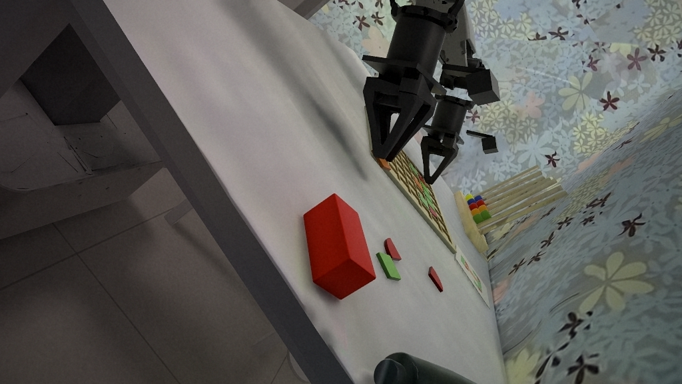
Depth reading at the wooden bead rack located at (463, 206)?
It's roughly 107.5 cm from the lens.
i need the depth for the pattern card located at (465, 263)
The camera is 73.0 cm from the pattern card located at (465, 263).
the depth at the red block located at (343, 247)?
Around 27.2 cm.
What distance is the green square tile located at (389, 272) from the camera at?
38.8 cm.
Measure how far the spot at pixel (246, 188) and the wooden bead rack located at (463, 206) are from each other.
That's roughly 87.7 cm.
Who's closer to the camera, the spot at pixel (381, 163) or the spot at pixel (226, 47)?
The spot at pixel (226, 47) is nearer.
